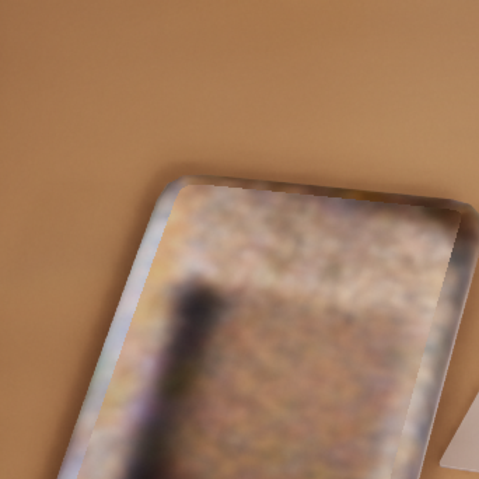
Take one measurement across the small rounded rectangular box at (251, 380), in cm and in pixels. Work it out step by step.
Actual size ≈ 5.6 cm
Opposite edges: (105, 342), (431, 428)
Apparent size = √((431 − 105)² + (428 − 342)²) = 337 px
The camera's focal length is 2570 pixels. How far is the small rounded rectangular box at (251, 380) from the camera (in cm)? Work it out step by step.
Distance from the camera = focal length × actual size ÷ apparent size = 2570 × 5.6 ÷ 337 = 42.7 cm
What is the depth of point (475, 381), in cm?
44.0
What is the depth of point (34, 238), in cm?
45.4
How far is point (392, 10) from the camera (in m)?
0.49
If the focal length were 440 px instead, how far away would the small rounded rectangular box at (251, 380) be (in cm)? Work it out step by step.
Distance from the camera = focal length × actual size ÷ apparent size = 440 × 5.6 ÷ 337 = 7.3 cm
